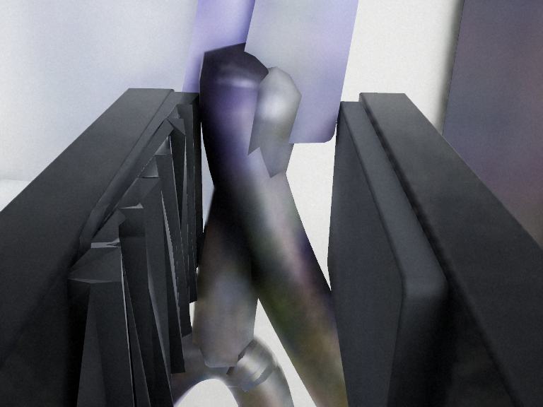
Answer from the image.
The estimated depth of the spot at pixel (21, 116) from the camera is 17.2 centimeters.
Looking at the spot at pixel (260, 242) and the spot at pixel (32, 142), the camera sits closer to the spot at pixel (260, 242).
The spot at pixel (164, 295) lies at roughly 5.7 centimeters from the camera.
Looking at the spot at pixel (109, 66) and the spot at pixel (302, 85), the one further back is the spot at pixel (109, 66).
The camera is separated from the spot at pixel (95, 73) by 16.8 centimeters.
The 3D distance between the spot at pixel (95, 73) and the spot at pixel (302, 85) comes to 11.1 centimeters.
